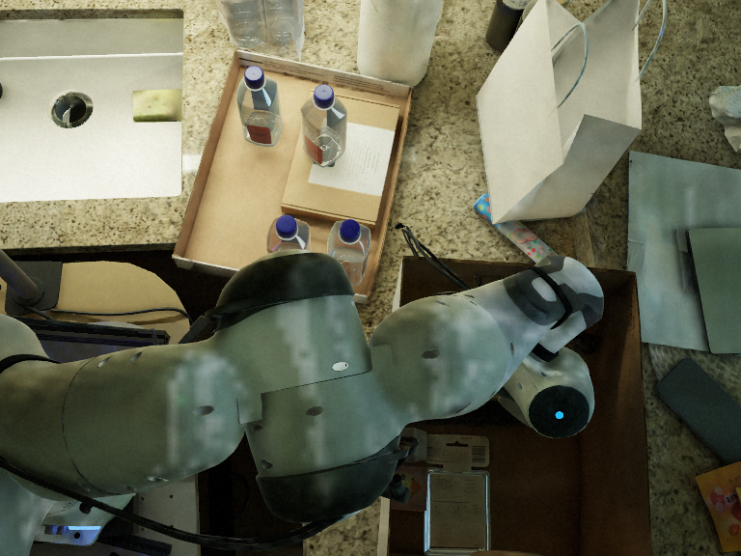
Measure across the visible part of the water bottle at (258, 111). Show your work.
Real size ≈ 7.1 cm
Edge pixels: (238, 113), (280, 109)
Size in the image = sqrt((280 - 238)^2 + (113 - 109)^2) = 42 px
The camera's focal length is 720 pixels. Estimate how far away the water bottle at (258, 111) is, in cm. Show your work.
Distance = focal length * real size / size in the image = 720 * 7.1 / 42 = 121.7 cm
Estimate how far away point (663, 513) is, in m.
1.002
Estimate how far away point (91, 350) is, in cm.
107.2
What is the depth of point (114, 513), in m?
0.520
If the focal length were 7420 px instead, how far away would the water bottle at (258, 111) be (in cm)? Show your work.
Distance = focal length * real size / size in the image = 7420 * 7.1 / 42 = 1254.3 cm
